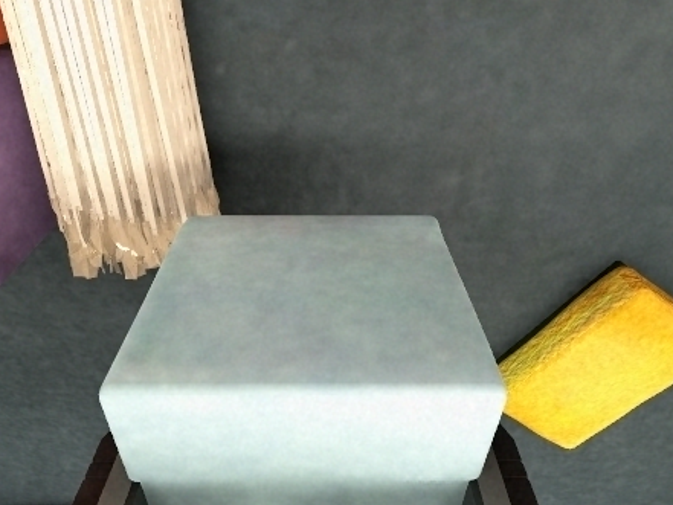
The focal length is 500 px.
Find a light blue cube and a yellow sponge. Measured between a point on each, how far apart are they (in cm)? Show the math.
Light blue cube: at (386, 376), depth ≈ 8.7 cm
Yellow sponge: at (614, 328), depth ≈ 24.7 cm
Difference in the image plane ≈ 13.2 cm
Depth difference = 24.7 - 8.7 = 16.0 cm
Straight-line distance = sqrt(difference in the image plane^2 + depth difference^2) = sqrt(13.2^2 + 16.0^2) = 20.7 cm
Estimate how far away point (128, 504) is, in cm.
9.4
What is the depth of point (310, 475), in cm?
9.7
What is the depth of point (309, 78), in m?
0.21
